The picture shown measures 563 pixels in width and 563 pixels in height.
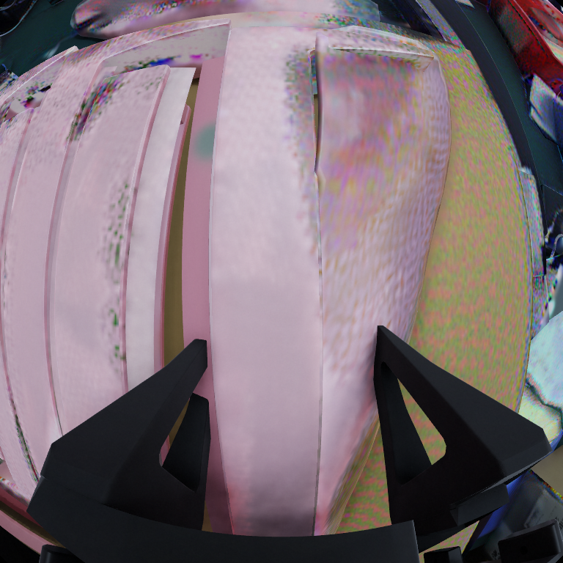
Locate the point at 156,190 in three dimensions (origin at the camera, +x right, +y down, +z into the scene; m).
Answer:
(-0.047, -0.034, 0.090)

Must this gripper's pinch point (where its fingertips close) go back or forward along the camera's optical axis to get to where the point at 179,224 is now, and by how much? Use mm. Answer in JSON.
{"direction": "forward", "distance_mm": 20}

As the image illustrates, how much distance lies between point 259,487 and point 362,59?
0.196 metres

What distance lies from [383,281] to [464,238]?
6.7 centimetres

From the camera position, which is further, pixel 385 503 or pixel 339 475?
pixel 385 503

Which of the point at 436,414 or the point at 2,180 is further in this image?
the point at 2,180

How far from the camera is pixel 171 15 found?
179 millimetres

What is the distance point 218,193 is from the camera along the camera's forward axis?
0.292 ft

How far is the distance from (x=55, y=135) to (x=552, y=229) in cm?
45.5

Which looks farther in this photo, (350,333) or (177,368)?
(350,333)

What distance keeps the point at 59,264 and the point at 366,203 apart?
0.127 metres

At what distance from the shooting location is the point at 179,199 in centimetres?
12.8

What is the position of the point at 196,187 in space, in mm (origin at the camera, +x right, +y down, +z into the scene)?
(-31, -34, 91)

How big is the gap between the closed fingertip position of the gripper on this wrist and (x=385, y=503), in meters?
0.134

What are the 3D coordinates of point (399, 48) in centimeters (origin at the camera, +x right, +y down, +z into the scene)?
(6.0, -11.9, 9.3)

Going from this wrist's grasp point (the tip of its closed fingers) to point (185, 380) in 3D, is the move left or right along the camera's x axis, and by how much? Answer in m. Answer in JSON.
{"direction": "left", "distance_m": 0.033}

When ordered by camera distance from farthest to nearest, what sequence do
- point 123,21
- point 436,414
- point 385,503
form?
point 123,21
point 385,503
point 436,414

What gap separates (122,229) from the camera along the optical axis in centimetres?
8.5

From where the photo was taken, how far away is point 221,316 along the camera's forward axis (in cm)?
8.8

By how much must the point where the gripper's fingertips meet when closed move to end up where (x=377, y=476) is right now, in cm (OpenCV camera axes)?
(5.1, 9.3, 1.7)

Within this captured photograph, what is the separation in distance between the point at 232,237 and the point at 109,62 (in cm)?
12.9

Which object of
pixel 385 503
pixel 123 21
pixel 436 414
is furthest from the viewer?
pixel 123 21

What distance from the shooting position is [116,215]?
0.279 feet

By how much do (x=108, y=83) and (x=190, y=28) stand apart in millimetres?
50

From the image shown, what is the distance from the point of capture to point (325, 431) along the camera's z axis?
90mm

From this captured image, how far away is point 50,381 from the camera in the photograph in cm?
8.7

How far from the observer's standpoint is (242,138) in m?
0.089
